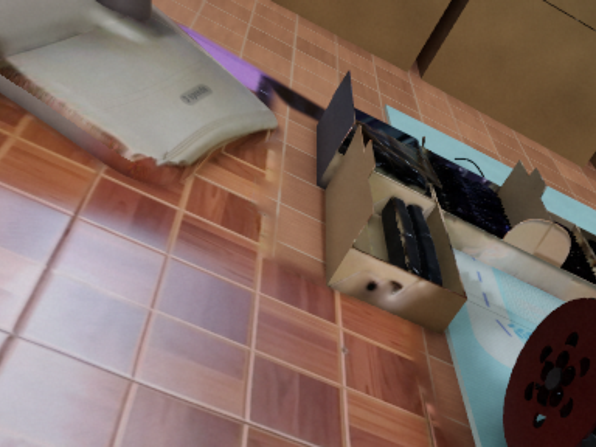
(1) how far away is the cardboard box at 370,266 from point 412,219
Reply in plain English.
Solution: Roughly 22.2 centimeters.
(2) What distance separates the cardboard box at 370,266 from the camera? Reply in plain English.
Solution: I'd estimate 95.3 centimeters.
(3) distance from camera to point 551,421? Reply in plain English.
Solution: About 76.1 centimeters.
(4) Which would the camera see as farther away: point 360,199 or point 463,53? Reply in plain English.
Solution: Probably point 463,53.
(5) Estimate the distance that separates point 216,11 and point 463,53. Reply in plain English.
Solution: roughly 64.6 centimeters
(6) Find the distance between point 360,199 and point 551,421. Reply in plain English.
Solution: The distance is about 34.5 centimeters.
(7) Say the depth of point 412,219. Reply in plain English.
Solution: 115.5 centimeters or so.
